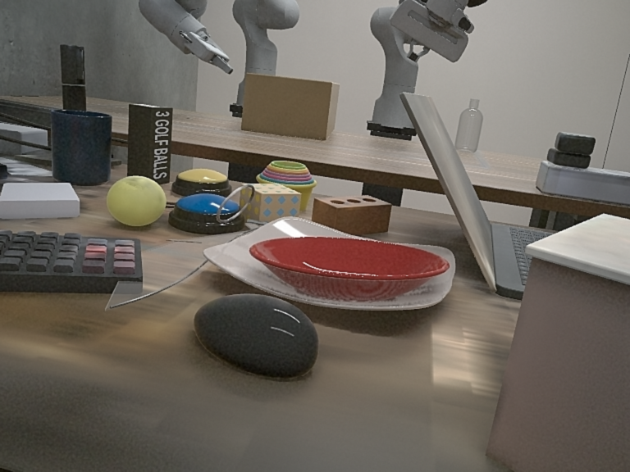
Judging by eye, the laptop is 27.3 inches from the camera.
The depth at the clear bottle is 55.4 inches.
Measured across, the black mouse comes to 2.1 inches.
